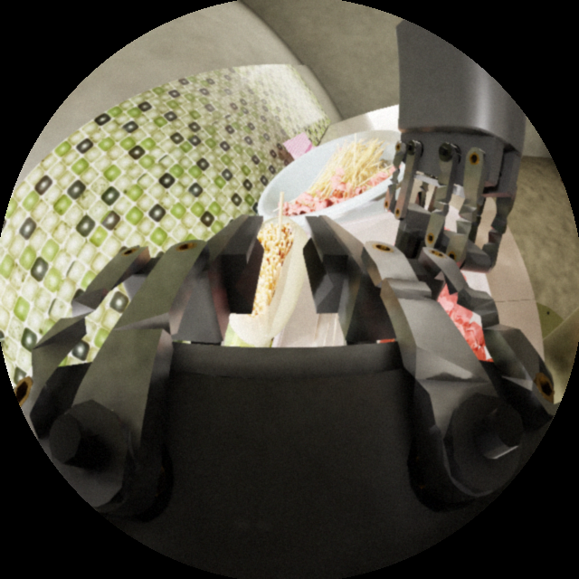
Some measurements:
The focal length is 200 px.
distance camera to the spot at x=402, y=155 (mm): 105
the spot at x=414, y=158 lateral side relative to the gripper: right
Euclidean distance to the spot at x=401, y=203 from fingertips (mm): 84
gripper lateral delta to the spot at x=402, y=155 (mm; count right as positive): +83
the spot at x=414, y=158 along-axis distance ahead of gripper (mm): 10
